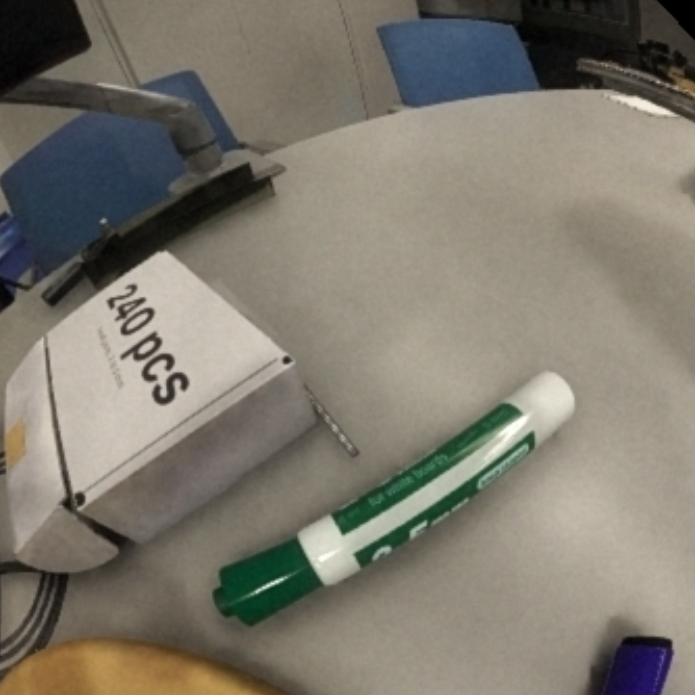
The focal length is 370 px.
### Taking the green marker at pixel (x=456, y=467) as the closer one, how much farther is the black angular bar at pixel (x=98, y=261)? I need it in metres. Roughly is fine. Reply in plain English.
Measured from the camera, the black angular bar at pixel (x=98, y=261) sits behind the green marker at pixel (x=456, y=467) by 0.11 m.

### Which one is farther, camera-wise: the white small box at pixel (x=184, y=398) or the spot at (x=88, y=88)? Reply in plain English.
Given the white small box at pixel (x=184, y=398) and the spot at (x=88, y=88), the farther one from the lens is the spot at (x=88, y=88).

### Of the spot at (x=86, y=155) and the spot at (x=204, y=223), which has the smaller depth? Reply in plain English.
Of the spot at (x=204, y=223) and the spot at (x=86, y=155), the one nearer the lens is the spot at (x=204, y=223).

